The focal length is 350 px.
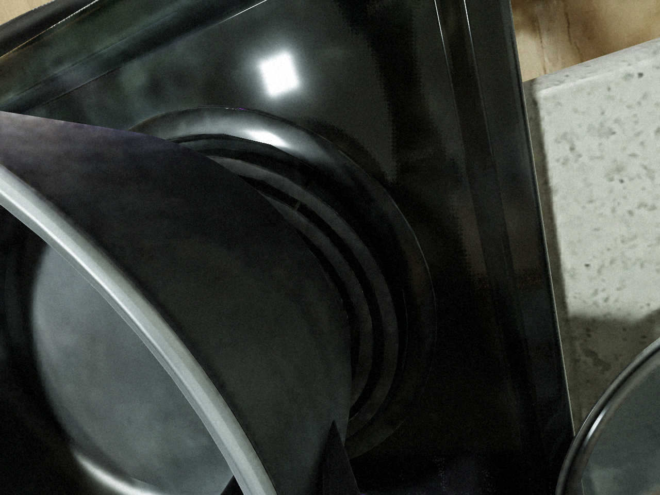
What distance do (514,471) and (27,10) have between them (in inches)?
68.07

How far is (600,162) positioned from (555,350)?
103mm

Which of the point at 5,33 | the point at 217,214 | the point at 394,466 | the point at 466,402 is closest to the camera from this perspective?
the point at 217,214

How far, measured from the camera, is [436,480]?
0.212 m

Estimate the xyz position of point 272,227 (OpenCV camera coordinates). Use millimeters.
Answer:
(-18, -6, 105)

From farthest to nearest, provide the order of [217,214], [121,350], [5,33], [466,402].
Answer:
[5,33] → [466,402] → [121,350] → [217,214]

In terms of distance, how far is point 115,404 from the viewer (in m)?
0.165

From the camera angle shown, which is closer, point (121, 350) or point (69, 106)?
point (121, 350)

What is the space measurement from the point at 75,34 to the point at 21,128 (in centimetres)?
14.3

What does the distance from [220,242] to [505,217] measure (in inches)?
4.81

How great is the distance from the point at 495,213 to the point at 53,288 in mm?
199

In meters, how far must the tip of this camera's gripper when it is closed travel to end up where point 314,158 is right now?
0.116

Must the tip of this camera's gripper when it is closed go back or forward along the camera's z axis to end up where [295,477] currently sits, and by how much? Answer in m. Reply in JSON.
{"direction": "back", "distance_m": 0.031}

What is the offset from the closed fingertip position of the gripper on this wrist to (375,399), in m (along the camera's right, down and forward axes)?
(0.032, 0.031, 0.095)

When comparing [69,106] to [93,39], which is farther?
[69,106]

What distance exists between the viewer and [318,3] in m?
0.148

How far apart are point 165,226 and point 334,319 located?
0.213ft

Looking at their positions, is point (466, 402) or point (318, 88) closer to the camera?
point (318, 88)

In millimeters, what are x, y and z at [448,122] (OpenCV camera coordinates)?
(52, -54, 150)

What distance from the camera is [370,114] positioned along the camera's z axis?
0.156 meters

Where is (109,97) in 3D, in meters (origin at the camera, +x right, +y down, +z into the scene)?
(-0.117, -0.080, 0.184)

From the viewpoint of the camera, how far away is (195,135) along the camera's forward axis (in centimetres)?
17.2

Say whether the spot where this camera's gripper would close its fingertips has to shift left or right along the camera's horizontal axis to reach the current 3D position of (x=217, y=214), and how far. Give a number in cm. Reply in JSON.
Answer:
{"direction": "left", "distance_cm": 2.1}

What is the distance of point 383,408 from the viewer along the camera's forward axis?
19.8 cm

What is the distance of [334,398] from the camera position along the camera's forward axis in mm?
95

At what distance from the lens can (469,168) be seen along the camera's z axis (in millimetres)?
153

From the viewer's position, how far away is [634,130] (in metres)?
0.176
